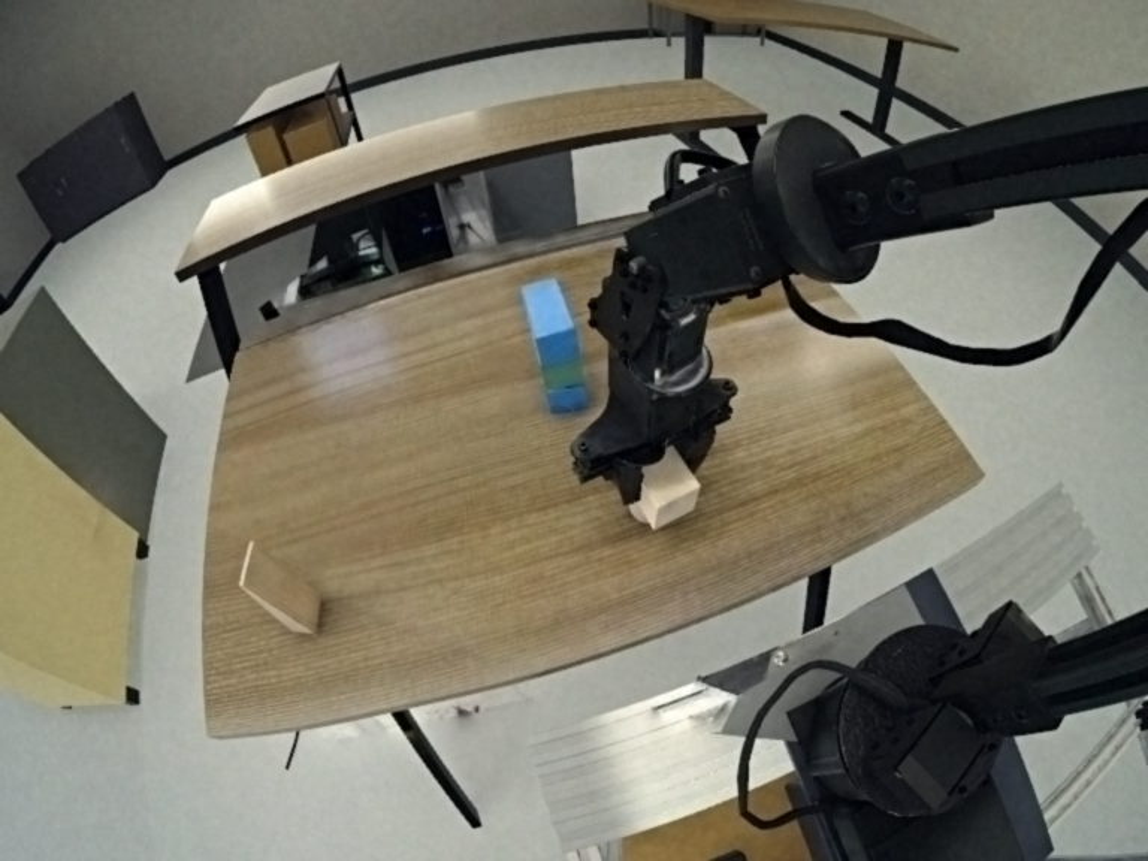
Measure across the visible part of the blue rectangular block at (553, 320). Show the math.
True size: about 2.9 cm
Opposite edges: (530, 327), (572, 316)
Apparent size = sqrt((572 - 530)^2 + (327 - 316)^2) = 43 px
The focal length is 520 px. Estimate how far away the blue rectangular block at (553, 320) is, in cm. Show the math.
Depth = focal length * true size / apparent size = 520 * 2.9 / 43 = 35.1 cm
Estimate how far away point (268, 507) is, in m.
0.380
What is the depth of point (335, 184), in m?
0.437
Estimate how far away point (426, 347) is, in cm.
47.4
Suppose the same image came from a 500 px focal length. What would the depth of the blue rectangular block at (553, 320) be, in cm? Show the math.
Depth = focal length * true size / apparent size = 500 * 2.9 / 43 = 33.7 cm
